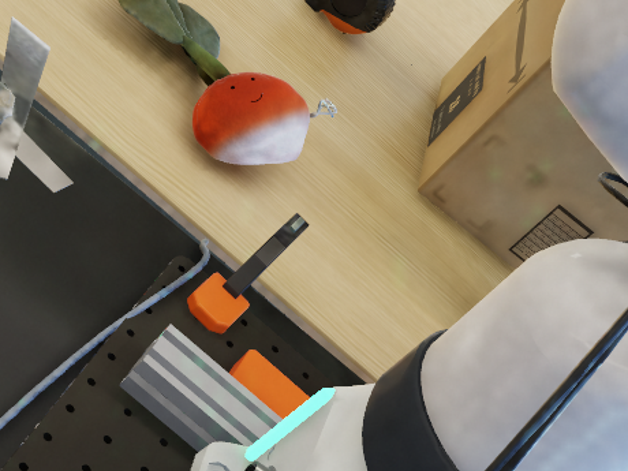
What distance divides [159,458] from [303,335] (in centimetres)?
19.1

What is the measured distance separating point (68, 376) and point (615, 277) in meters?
0.32

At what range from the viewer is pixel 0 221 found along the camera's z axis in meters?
0.79

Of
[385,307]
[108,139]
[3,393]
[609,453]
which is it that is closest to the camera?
[609,453]

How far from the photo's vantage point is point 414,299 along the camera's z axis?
1.06m

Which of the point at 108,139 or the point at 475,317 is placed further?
the point at 108,139

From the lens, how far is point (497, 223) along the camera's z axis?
3.812 ft

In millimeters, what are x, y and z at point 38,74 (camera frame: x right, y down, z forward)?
(-179, -105, 896)

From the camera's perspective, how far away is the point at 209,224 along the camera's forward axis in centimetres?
95.6

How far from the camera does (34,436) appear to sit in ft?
2.25

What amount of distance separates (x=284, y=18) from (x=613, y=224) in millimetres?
340

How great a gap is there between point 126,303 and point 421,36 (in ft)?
2.12

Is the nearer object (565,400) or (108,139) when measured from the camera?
(565,400)

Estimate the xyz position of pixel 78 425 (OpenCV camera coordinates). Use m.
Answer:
(-0.122, 0.098, 0.710)

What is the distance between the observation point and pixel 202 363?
0.76 m

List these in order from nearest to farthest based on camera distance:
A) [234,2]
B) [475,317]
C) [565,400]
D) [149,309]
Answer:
1. [565,400]
2. [475,317]
3. [149,309]
4. [234,2]

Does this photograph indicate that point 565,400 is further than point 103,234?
No

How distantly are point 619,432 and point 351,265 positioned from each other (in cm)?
49.0

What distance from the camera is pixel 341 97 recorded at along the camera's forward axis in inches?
46.78

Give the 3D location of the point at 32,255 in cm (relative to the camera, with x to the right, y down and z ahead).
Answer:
(-16.1, 1.2, 78.7)

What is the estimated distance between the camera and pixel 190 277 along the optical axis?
829mm

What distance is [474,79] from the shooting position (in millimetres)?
1218

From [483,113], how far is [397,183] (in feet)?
0.30
